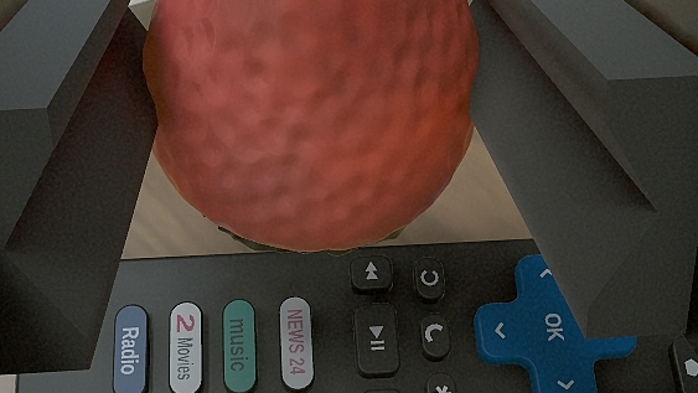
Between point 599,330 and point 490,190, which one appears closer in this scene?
point 599,330

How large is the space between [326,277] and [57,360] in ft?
0.384

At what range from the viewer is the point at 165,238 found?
0.689 ft

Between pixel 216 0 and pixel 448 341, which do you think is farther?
pixel 448 341

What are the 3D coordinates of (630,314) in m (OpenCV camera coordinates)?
(0.021, 0.009, 0.074)

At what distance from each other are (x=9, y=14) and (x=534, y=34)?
44mm

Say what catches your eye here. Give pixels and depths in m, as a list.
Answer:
- red strawberry [278,146]: 0.109 m

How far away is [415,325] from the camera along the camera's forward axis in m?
0.184

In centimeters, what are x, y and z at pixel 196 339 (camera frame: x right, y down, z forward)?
(-2.7, 2.5, 17.9)

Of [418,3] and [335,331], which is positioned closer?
[418,3]

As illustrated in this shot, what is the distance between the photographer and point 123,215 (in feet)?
0.296

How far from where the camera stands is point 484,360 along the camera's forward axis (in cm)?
18.1

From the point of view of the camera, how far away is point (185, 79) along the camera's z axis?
4.27 inches

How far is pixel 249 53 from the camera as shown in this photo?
10.0 cm

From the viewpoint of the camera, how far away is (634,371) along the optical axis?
0.594ft

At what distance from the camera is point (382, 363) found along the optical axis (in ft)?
0.583

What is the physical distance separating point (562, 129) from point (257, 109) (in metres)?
0.033

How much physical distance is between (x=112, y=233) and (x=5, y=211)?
0.062 feet
